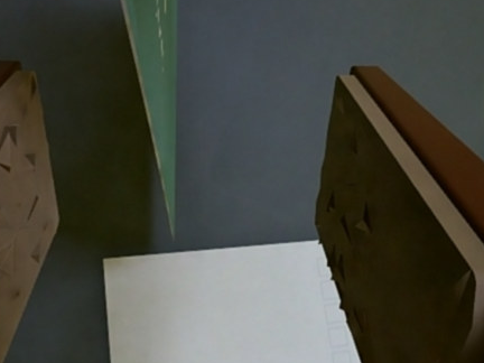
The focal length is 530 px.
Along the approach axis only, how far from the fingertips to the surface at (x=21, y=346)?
5cm
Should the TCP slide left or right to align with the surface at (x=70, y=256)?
Left
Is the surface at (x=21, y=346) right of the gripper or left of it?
Left
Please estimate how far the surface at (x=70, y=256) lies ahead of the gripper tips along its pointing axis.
7cm
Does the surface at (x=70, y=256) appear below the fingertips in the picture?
Yes
